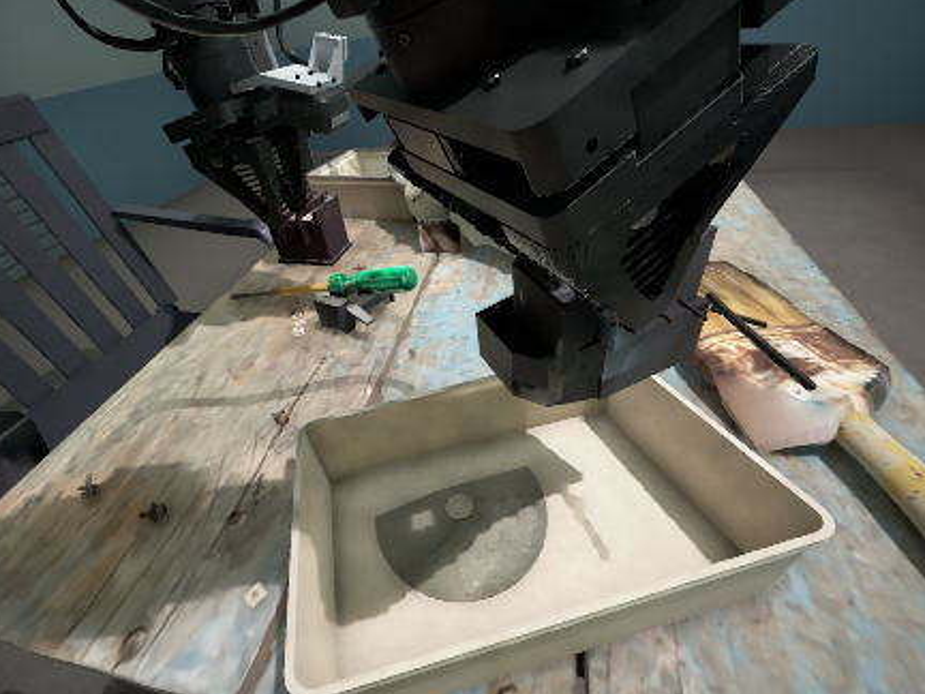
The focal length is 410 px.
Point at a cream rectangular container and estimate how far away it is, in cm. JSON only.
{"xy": [624, 536], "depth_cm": 21.9}
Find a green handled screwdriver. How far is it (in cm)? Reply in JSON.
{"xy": [386, 281], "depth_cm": 37.1}
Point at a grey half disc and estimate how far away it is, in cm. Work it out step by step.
Pixel: (495, 542)
Endpoints: (388, 565), (547, 519)
Span in the image = √((547 − 388)² + (565 − 519)²) = 166 px
Physical span ≈ 9.0 cm
Depth = focal length × physical span / span in the image = 410 × 9.0 / 166 = 22.2 cm
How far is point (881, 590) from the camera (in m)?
0.19
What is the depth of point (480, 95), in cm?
7.7
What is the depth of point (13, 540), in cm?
26.8
